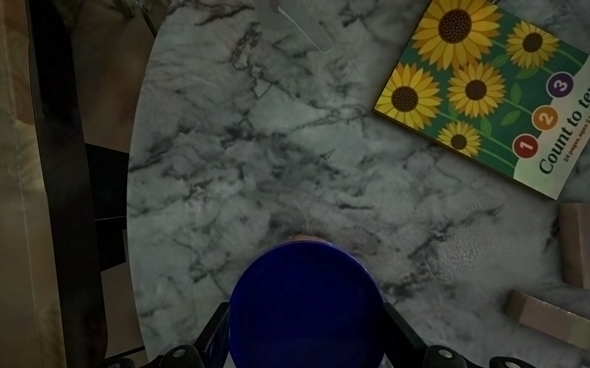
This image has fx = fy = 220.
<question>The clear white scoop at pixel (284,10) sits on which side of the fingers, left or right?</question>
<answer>Left.</answer>
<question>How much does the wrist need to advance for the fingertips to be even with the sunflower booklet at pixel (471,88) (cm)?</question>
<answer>6.9 centimeters.</answer>
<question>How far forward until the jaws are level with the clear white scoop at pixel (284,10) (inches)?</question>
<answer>2.0 inches.</answer>
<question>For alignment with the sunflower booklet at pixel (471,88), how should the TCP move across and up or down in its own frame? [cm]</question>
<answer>Right 16.1 centimeters, then up 17.0 centimeters.</answer>
